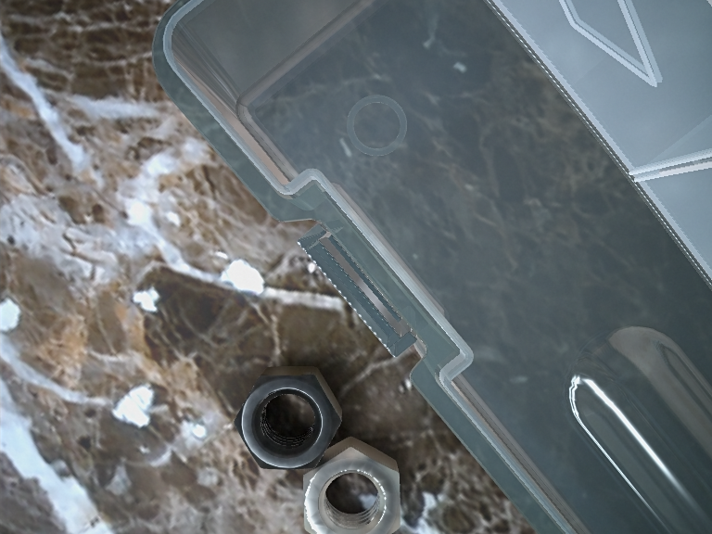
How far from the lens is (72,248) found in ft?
0.495

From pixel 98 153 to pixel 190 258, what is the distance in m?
0.032

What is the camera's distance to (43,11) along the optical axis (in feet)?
0.490

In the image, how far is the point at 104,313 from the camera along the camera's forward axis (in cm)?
15.1

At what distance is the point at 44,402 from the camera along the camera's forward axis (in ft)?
0.497

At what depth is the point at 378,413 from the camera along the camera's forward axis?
6.00 inches

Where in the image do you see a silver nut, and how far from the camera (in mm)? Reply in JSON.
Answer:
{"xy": [330, 523], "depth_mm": 143}

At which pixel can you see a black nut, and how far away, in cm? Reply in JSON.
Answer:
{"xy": [312, 382], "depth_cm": 14.0}

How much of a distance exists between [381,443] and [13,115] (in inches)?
4.53

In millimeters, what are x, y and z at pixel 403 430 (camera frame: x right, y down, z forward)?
(11, 39, 152)

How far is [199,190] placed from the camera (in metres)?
0.151

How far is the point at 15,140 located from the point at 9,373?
54mm

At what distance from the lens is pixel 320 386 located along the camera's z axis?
14.0cm

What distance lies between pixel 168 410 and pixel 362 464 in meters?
0.048

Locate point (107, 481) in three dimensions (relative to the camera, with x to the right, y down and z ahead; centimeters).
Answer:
(-5.9, 5.1, 15.2)

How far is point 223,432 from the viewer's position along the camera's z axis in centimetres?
15.2
